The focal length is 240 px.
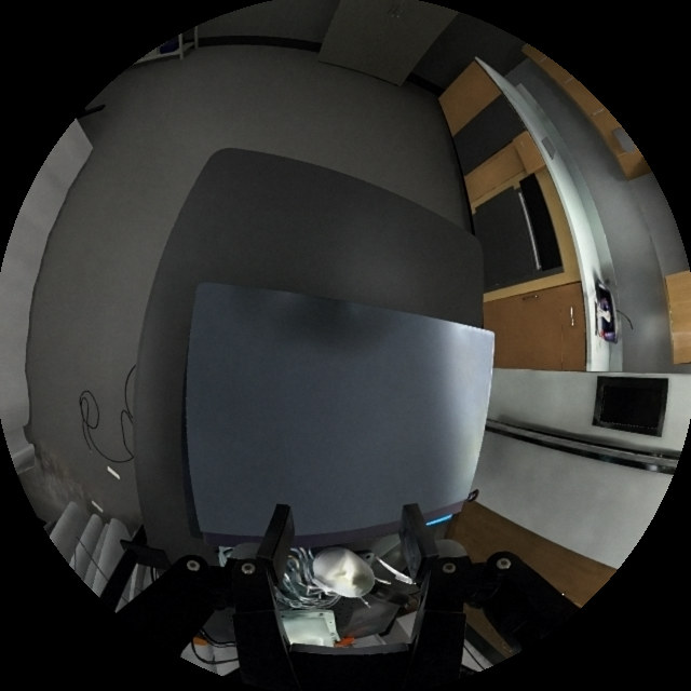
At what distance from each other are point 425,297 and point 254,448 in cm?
36.2

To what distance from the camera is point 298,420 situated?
0.197m

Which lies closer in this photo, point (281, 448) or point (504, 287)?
point (281, 448)

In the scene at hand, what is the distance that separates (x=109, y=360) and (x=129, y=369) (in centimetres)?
14.8

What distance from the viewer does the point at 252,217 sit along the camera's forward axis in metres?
0.317

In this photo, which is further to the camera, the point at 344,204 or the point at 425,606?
the point at 344,204

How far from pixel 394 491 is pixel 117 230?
173.2cm

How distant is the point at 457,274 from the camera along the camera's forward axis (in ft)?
1.450

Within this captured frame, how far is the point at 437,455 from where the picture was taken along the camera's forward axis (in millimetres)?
247

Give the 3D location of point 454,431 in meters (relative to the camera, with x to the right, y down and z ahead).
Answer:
(0.128, 0.101, 0.255)

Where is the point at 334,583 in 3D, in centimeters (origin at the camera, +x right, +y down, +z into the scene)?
(-1.7, 36.4, 24.4)

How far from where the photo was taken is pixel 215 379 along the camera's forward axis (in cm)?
17.5

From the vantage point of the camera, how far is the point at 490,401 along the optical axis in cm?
122.3

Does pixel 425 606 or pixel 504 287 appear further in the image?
pixel 504 287

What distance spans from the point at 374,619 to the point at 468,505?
4.310 ft

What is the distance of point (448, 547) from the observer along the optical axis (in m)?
0.065

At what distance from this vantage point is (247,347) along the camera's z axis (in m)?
0.185
